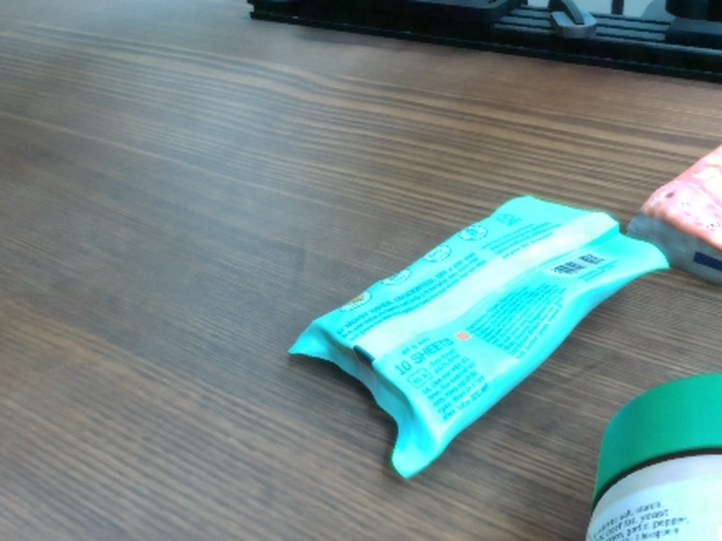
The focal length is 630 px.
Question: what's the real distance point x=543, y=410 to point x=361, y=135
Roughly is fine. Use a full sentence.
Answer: The segment joining point x=543, y=410 and point x=361, y=135 has a length of 23 centimeters.

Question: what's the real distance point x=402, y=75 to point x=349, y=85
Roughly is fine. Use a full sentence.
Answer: The segment joining point x=402, y=75 and point x=349, y=85 has a length of 4 centimeters.

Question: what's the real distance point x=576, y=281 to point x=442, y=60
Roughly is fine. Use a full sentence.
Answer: The segment joining point x=576, y=281 and point x=442, y=60 has a length of 31 centimeters.

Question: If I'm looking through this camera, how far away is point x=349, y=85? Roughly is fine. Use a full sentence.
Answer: The camera's distance to point x=349, y=85 comes out to 46 centimeters.

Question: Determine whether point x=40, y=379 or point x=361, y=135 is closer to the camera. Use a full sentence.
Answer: Of point x=40, y=379 and point x=361, y=135, nearest the camera position is point x=40, y=379.

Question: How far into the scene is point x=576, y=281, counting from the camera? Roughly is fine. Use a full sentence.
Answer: The photo places point x=576, y=281 at a depth of 21 centimeters.

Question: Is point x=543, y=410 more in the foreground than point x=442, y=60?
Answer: Yes.

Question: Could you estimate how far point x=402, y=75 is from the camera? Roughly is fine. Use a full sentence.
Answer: Relative to the camera, point x=402, y=75 sits at a depth of 46 centimeters.

